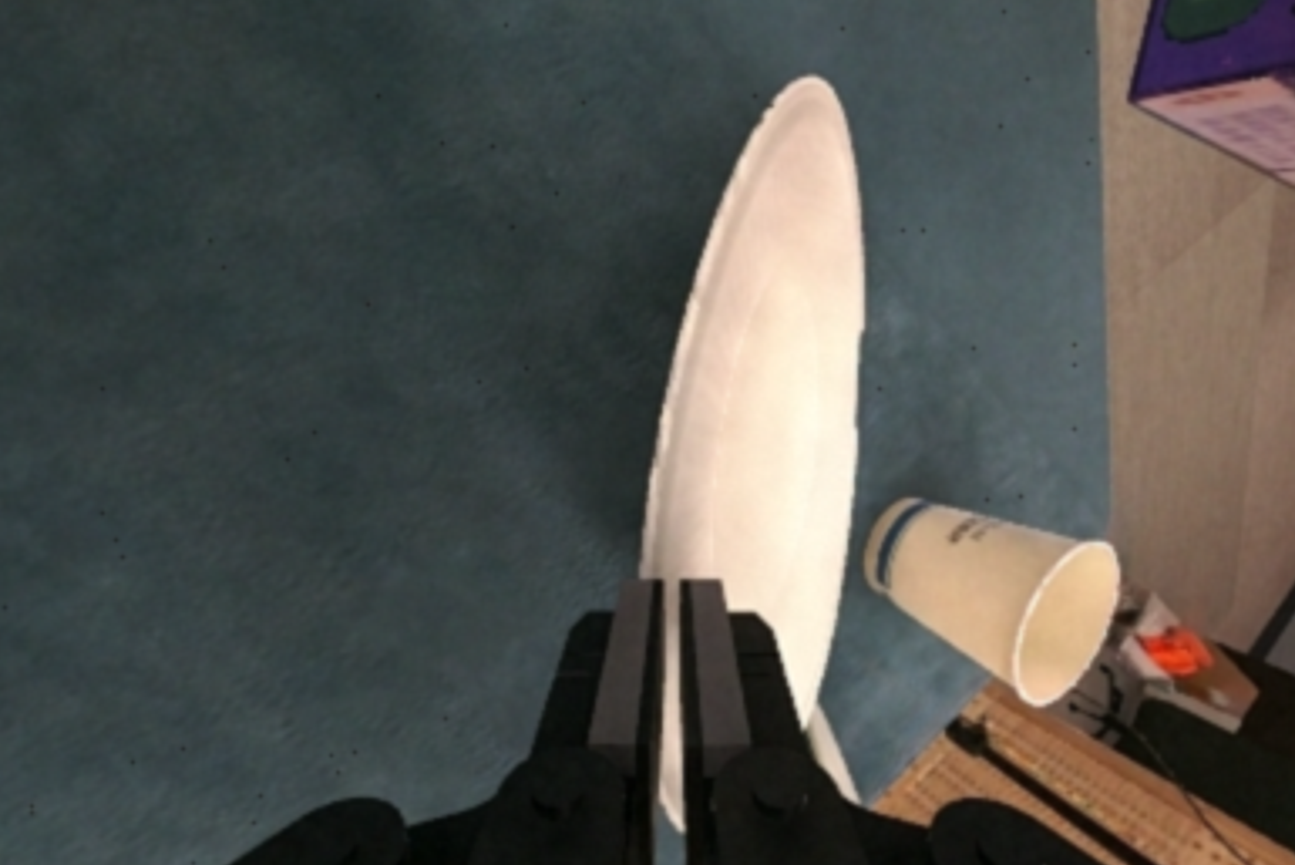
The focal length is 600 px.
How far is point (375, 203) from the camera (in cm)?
15.8
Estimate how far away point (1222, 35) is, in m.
0.099
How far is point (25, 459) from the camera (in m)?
0.134
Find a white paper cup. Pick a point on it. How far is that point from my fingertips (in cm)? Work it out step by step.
Where the fingertips would meet: at (671, 656), depth: about 9.4 cm
White paper cup: at (1004, 590), depth: about 23.6 cm
Ahead = object depth - fingertip depth = 23.6 - 9.4 = 14.2 cm
Right of the fingertips: about 12.9 cm
Down from the fingertips: about 2.9 cm
Total distance = sqrt(ahead^2 + right^2 + down^2) = sqrt(14.2^2 + 12.9^2 + 2.9^2) = 19.4 cm
